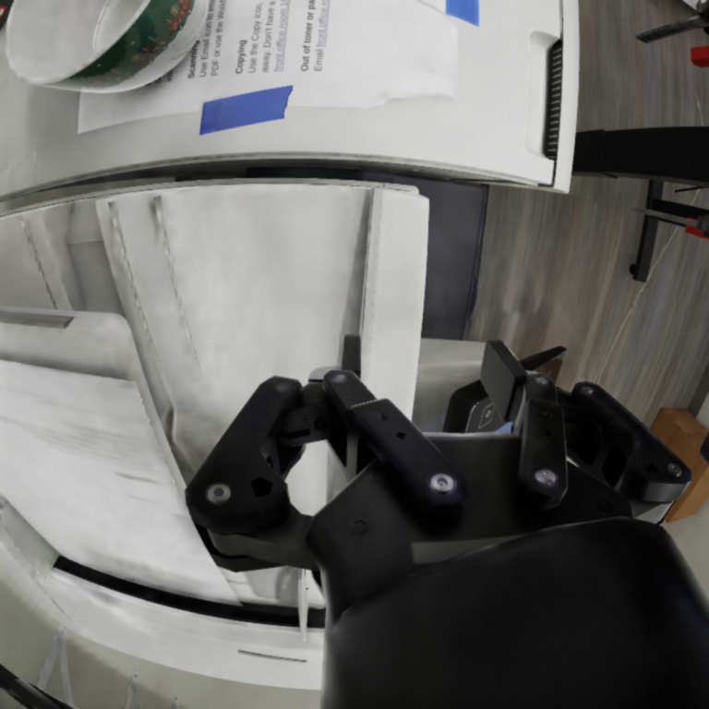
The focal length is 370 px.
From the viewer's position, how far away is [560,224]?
1158mm

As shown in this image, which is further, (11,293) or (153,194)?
(11,293)

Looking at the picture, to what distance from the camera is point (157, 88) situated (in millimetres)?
182

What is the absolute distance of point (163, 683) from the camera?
30.52 inches

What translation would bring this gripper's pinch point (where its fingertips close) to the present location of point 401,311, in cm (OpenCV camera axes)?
(-0.5, -2.3, 3.6)

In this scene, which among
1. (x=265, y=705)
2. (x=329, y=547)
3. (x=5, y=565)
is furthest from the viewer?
(x=265, y=705)

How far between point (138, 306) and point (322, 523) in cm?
19.2

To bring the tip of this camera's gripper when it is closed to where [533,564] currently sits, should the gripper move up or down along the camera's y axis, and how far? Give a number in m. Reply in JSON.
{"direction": "down", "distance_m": 0.027}

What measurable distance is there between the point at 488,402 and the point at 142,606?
355 millimetres

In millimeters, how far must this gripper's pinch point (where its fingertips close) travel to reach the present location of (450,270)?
266

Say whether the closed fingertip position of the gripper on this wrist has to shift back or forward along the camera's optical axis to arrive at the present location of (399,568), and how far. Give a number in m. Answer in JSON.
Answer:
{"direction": "back", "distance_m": 0.111}

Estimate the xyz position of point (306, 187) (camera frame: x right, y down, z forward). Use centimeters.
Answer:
(-2.6, -9.3, 18.8)

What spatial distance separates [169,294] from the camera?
19.6 centimetres

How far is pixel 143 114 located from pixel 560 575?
306mm

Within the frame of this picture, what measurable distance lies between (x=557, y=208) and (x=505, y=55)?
1197 millimetres

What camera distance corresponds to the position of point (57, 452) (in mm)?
151

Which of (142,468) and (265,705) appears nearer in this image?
(142,468)

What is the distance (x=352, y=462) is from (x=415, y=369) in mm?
127

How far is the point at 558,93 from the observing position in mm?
192

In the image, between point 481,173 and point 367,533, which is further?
point 481,173

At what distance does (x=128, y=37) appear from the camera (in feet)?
0.346

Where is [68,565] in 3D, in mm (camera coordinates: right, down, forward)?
(-325, 240, 275)

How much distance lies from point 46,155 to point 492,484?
364 mm

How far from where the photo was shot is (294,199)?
0.628 feet

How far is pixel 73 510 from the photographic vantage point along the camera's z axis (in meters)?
0.188

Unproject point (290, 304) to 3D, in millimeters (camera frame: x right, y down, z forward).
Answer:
(-40, -31, 224)

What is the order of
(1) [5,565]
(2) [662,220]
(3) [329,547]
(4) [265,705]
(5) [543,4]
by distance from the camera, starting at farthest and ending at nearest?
1. (4) [265,705]
2. (2) [662,220]
3. (1) [5,565]
4. (5) [543,4]
5. (3) [329,547]
